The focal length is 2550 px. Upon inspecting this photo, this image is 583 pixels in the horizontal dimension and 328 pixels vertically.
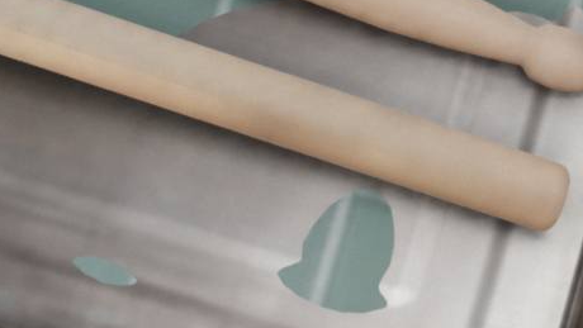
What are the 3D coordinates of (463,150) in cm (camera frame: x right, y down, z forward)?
(3.7, -0.3, 55.3)

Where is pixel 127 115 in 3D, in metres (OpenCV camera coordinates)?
(-0.037, -0.011, 0.570)

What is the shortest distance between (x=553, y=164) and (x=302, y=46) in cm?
6.5

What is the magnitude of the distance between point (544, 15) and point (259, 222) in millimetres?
84

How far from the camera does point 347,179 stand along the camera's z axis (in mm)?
568

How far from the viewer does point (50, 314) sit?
1.810 ft

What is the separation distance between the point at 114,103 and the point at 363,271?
0.068 metres

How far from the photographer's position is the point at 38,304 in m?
0.552

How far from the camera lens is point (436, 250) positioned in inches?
22.17

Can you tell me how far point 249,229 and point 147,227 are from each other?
0.022 metres

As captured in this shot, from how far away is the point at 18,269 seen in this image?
1.822ft

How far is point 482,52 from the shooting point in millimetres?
572

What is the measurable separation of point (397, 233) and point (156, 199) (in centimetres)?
5.4

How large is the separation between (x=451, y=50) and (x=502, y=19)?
0.056ft

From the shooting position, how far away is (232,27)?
58.0 centimetres

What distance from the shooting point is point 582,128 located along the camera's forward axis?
0.576m

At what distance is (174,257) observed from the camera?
22.00 inches

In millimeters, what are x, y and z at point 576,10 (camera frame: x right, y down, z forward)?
(66, -35, 587)
